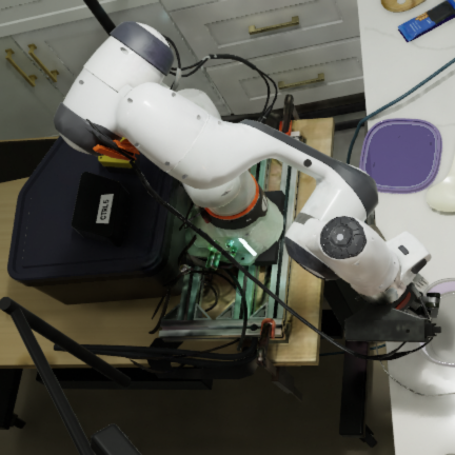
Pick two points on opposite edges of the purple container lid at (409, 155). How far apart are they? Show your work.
True size: about 16.6 cm
Edges: (360, 155), (441, 155)
Size in the image = 441 - 360 = 81 px
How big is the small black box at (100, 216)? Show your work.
True size: about 13.4 cm
Edges: (95, 241), (108, 178)
Size in the image = sqrt((108 - 95)^2 + (241 - 178)^2) = 64 px
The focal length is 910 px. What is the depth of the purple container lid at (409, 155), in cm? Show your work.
Depth = focal length * true size / size in the image = 910 * 16.6 / 81 = 186.5 cm
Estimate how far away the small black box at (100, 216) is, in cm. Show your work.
Depth = focal length * true size / size in the image = 910 * 13.4 / 64 = 190.5 cm
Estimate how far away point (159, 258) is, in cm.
184.3
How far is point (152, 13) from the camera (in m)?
2.503
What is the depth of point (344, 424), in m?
2.421
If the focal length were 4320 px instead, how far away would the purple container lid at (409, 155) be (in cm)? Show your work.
Depth = focal length * true size / size in the image = 4320 * 16.6 / 81 = 885.3 cm
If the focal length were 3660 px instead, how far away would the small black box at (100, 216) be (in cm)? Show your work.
Depth = focal length * true size / size in the image = 3660 * 13.4 / 64 = 766.3 cm
